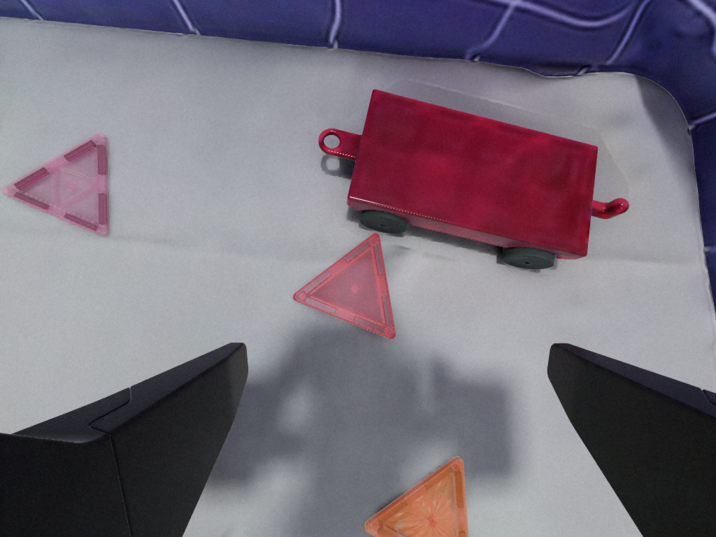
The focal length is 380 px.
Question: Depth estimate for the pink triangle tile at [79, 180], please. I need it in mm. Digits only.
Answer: 247

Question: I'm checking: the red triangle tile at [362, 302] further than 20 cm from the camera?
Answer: Yes

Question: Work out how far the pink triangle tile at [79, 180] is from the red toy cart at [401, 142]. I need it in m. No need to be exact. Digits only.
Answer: 0.21

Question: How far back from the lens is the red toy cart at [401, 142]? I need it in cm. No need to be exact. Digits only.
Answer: 23

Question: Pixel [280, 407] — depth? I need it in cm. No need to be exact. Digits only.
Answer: 24

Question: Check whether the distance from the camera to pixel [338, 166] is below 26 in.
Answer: Yes

